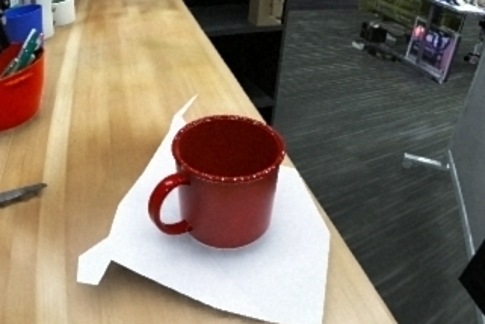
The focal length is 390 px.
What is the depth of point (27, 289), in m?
0.26
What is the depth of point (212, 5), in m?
2.06
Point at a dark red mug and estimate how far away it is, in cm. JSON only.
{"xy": [221, 182], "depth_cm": 26.3}
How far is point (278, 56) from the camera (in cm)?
200.6
